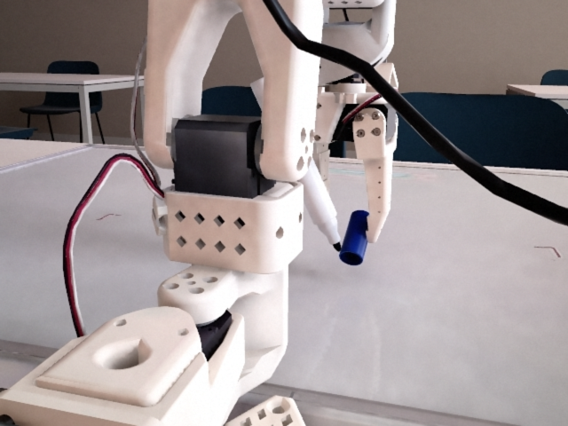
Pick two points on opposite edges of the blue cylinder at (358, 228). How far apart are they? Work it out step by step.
Real size ≈ 4.0 cm
Endpoints: (349, 264), (363, 210)
Size in pixels = √((363 - 349)² + (264 - 210)²) = 56 px
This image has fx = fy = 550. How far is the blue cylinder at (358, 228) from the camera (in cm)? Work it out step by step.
Distance from the camera = focal length × real size / size in pixels = 550 × 4.0 / 56 = 39.3 cm
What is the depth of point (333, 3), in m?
0.326
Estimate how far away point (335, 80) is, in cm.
34.8
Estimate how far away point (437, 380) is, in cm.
26.4
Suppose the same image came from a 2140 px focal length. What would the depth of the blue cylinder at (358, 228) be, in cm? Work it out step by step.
Distance from the camera = focal length × real size / size in pixels = 2140 × 4.0 / 56 = 152.9 cm
